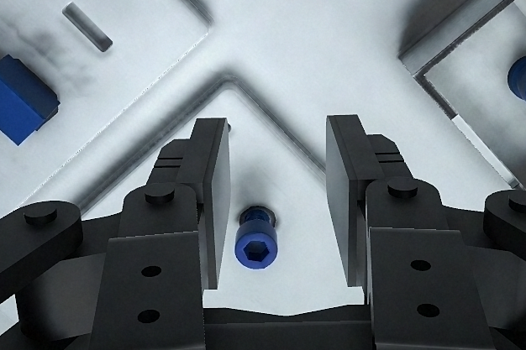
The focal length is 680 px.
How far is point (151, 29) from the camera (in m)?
0.200
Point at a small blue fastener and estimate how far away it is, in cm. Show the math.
Pixel: (251, 242)
Edges: (235, 239), (277, 239)
Size in the image = 277 - 235 = 42 px
Physical size ~ 1.2 cm
Distance from the camera = focal length * physical size / size in the image = 680 * 1.2 / 42 = 19.4 cm
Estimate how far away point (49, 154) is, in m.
0.212
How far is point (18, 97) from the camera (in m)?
0.190
